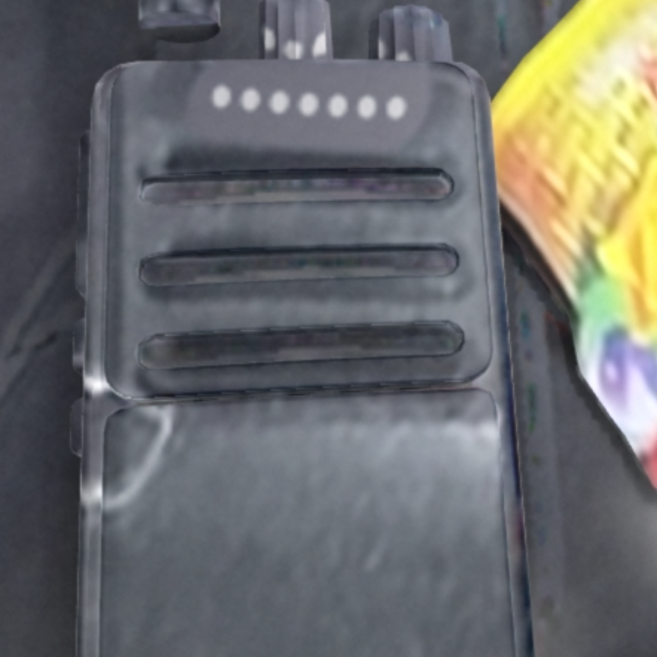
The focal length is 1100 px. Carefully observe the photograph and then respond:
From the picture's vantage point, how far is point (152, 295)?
134mm

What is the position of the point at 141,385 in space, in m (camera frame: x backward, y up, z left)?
(-0.132, -0.006, 0.021)

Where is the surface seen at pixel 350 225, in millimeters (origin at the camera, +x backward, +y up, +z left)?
(-136, 13, -3)

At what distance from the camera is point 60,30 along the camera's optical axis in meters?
0.180

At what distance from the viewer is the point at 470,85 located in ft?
0.466

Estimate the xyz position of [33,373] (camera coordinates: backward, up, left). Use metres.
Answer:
(-0.163, -0.006, 0.041)

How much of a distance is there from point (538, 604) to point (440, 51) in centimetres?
7.9

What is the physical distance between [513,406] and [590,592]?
0.038m

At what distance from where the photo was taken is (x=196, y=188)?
13.9 cm

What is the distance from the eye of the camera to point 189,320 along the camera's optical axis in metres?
0.133

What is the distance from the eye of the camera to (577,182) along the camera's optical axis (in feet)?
0.571

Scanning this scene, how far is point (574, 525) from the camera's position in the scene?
0.160 m

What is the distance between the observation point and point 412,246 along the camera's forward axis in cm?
13.6

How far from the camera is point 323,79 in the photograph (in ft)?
0.460
